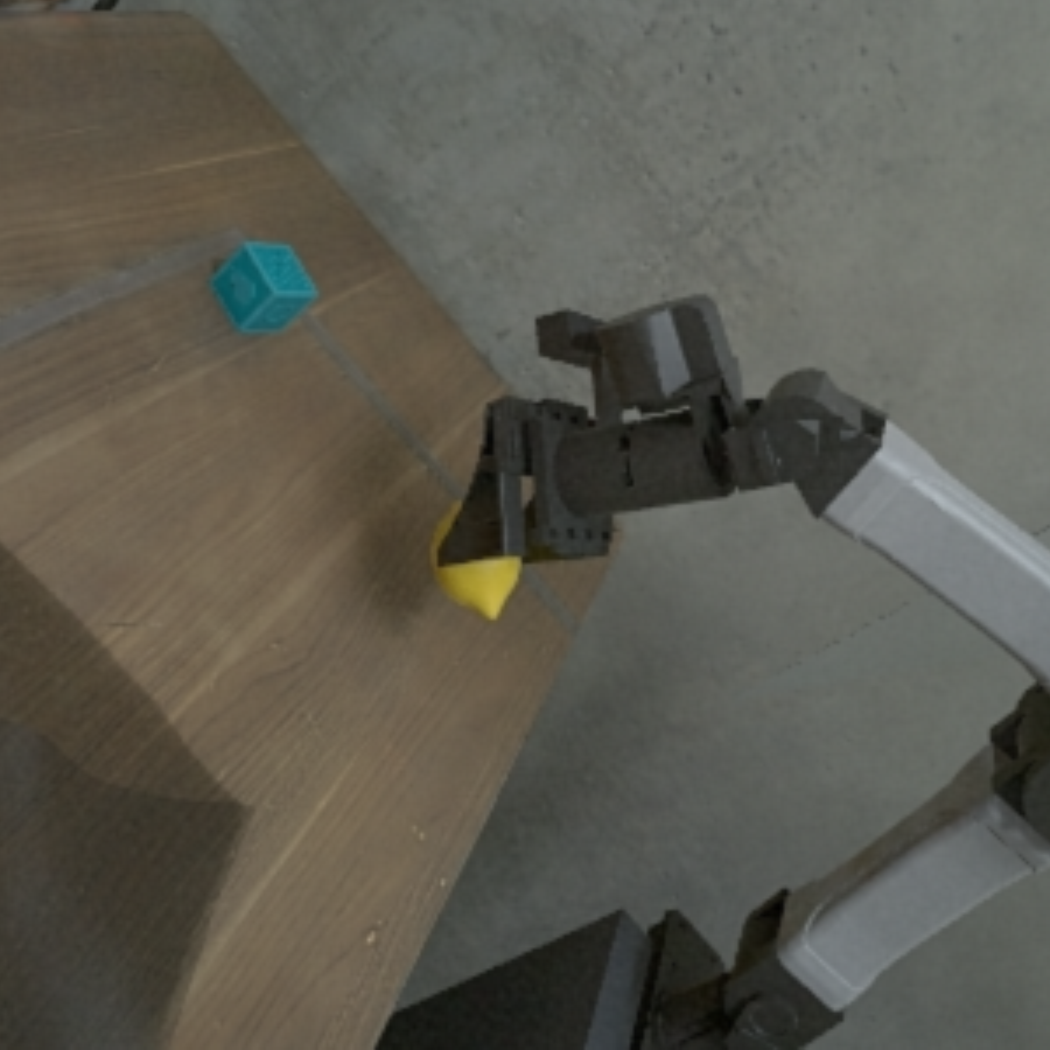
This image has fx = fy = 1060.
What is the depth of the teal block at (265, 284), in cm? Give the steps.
True span ≈ 7.8 cm
Opposite edges: (231, 319), (295, 255)
Span in the image = √((295 - 231)² + (319 - 255)²) = 91 px
Depth = focal length · true span / span in the image = 1060 · 7.8 / 91 = 90.9 cm
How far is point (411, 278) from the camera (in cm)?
116.3
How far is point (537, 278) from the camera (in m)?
1.14
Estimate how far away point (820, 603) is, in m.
1.17
